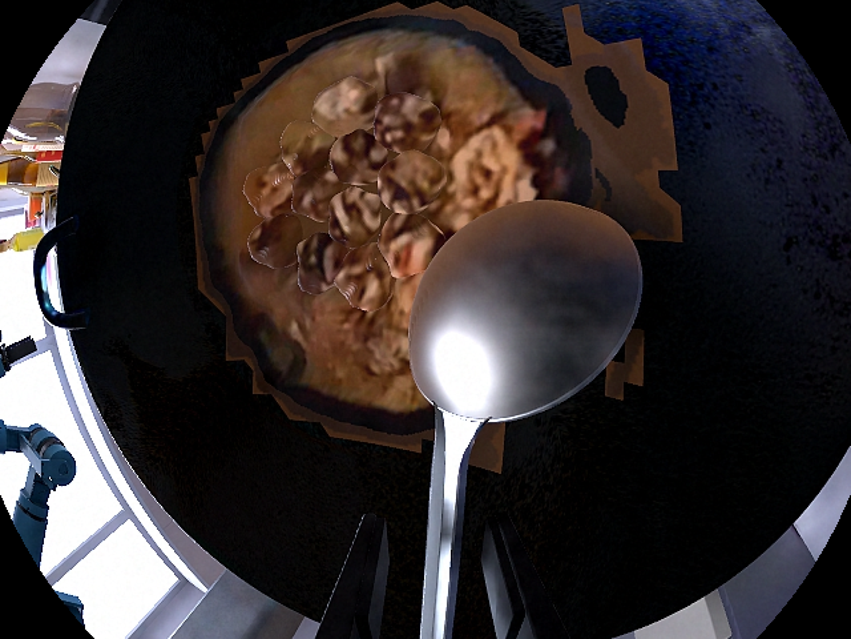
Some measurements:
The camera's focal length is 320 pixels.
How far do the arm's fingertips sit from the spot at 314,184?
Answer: 163 millimeters
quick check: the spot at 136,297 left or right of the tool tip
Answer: left
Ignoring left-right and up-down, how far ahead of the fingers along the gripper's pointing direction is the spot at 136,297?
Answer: 68 millimeters
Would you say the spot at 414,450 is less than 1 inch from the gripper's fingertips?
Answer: no
